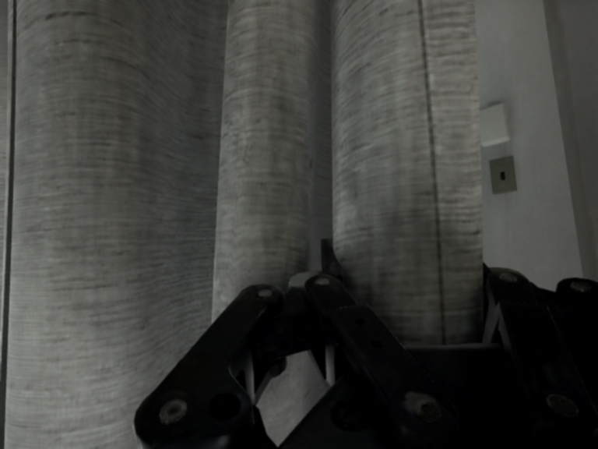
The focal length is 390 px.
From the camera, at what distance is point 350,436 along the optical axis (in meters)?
0.075

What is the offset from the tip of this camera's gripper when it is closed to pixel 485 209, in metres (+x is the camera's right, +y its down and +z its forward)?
(0.547, -0.062, 1.056)

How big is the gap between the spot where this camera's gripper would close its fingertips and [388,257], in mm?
50

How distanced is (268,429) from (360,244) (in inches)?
2.99

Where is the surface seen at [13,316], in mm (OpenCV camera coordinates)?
(-122, 39, 168)

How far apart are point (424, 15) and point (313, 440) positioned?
0.419 feet

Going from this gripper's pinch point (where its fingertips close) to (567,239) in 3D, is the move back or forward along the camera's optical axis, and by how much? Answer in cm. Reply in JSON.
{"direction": "forward", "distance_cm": 90.7}

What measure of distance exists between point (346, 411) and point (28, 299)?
0.149 meters

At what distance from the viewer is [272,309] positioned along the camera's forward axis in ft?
0.382

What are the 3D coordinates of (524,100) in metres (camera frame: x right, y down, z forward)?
(0.679, -0.372, 1.180)

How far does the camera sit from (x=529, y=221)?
114.4 centimetres

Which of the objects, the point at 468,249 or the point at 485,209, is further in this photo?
the point at 485,209

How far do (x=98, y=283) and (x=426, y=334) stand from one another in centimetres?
13.2

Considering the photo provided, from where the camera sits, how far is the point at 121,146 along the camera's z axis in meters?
0.174

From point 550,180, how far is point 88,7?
4.089 feet

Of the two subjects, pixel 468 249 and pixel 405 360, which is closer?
pixel 405 360

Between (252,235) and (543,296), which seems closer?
(543,296)

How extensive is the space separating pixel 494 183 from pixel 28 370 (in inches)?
50.55

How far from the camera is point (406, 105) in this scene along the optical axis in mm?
127

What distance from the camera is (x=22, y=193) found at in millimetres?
171

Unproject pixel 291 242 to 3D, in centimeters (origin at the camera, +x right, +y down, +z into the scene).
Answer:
(-0.3, 0.7, 15.4)

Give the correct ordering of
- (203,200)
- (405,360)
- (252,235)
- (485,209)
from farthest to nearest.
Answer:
(485,209) > (203,200) > (252,235) > (405,360)

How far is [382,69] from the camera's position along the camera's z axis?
0.438 feet

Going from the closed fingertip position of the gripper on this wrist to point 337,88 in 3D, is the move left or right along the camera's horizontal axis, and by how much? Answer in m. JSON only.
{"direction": "left", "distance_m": 0.022}

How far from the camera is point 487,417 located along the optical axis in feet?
0.254

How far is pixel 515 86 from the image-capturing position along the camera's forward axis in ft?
3.937

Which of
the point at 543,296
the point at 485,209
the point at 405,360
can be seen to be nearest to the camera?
the point at 405,360
